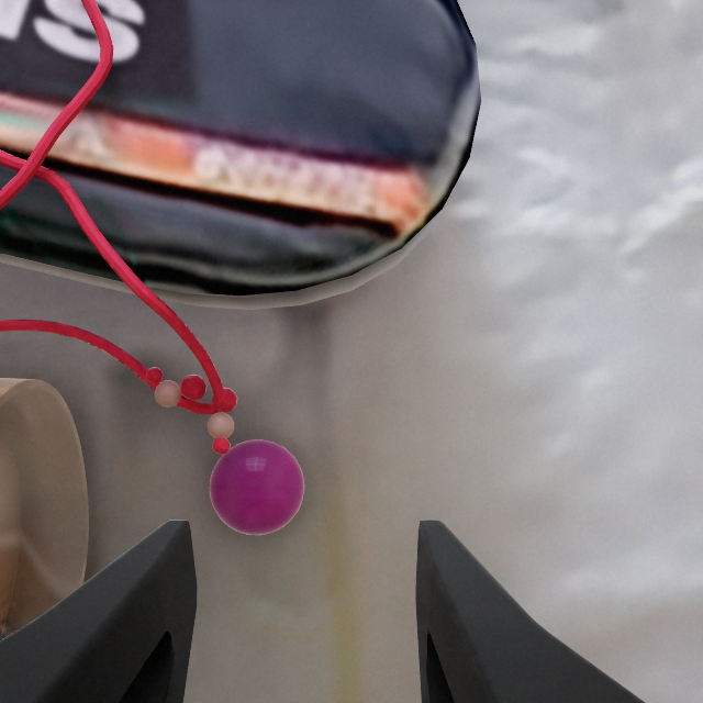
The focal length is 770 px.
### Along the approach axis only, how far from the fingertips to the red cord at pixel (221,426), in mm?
The forward distance from the fingertips along the gripper's pointing direction to the red cord at pixel (221,426) is 35 mm.

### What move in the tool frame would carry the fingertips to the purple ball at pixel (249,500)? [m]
The TCP reaches the purple ball at pixel (249,500) after a tool-frame translation of 0.014 m left, 0.021 m down and 0.041 m forward.

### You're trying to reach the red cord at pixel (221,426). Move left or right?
With the gripper as reference, the red cord at pixel (221,426) sits to the left.

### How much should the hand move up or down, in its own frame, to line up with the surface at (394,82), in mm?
In the tool frame, the vertical correction needed to align with the surface at (394,82) is 56 mm up.

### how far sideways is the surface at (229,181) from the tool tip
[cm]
The side-to-side move that centers the gripper on the surface at (229,181) is 1.4 cm left.

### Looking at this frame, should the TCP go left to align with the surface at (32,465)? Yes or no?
yes

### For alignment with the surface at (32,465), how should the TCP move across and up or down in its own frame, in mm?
The alignment correction needed for the surface at (32,465) in the gripper's own frame is 63 mm left and 23 mm down.

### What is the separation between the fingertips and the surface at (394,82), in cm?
The separation between the fingertips and the surface at (394,82) measures 8.0 cm.

